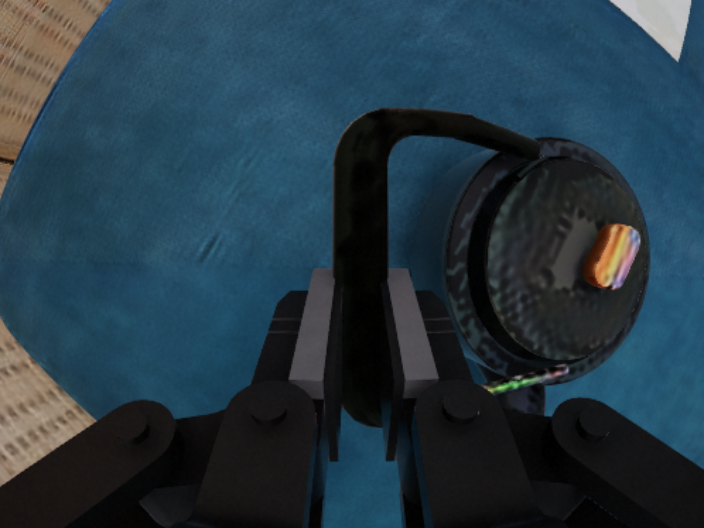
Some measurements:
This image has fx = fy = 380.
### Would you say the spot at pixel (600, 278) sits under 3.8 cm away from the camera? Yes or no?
no

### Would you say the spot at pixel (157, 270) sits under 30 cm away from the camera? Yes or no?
yes

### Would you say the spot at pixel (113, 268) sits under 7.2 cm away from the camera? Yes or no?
no

